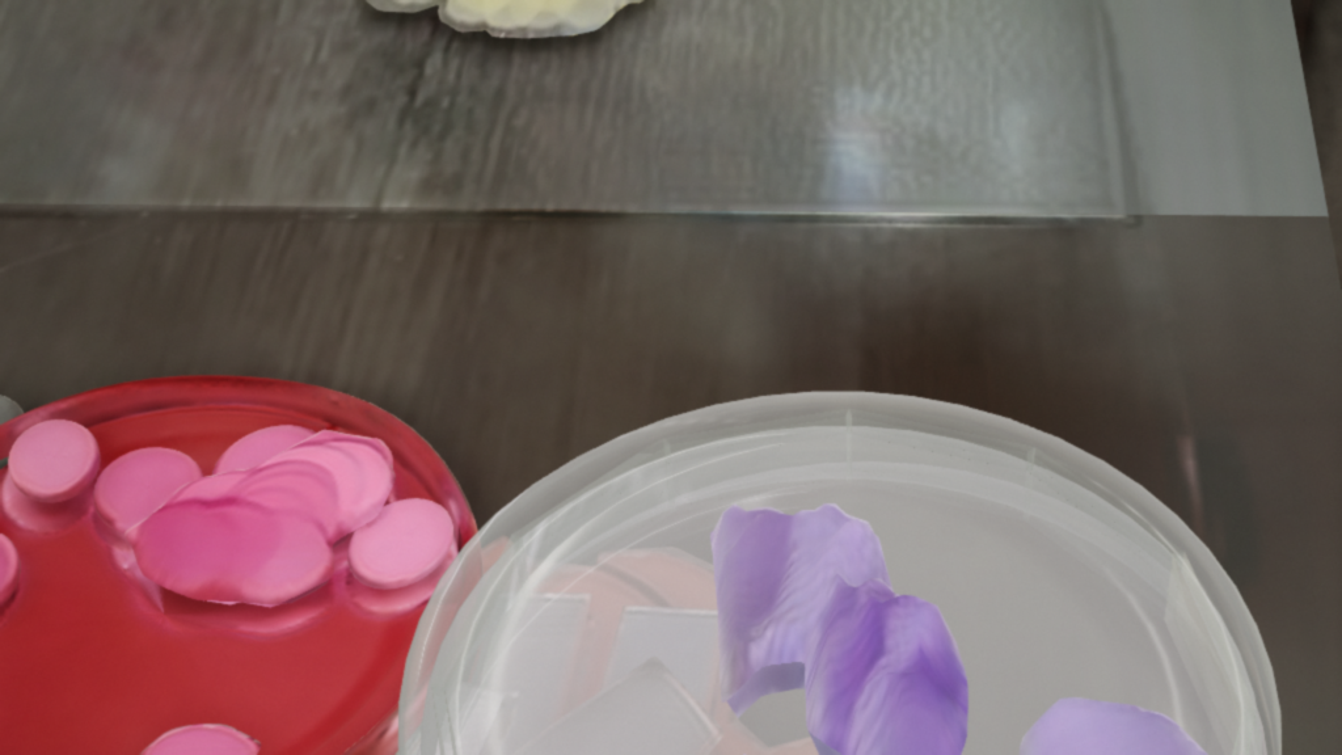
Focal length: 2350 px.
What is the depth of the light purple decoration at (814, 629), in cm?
25.5
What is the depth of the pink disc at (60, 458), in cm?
37.9
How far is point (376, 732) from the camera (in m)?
0.352
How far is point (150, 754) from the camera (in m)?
0.357
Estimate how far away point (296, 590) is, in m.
0.380
